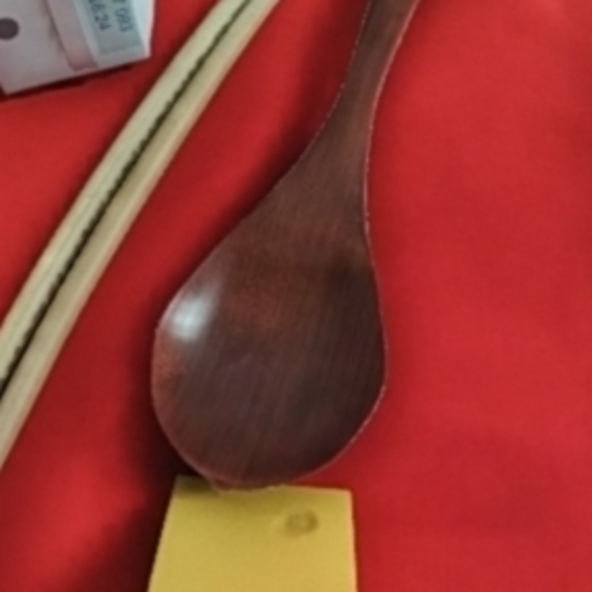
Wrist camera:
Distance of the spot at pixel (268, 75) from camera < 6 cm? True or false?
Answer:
false
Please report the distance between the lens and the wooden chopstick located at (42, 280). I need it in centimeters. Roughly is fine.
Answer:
13 cm
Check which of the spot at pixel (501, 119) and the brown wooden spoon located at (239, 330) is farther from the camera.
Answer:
the spot at pixel (501, 119)
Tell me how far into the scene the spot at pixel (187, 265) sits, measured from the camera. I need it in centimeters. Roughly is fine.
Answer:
13 cm
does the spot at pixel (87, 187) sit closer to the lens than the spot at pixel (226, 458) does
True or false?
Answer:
false
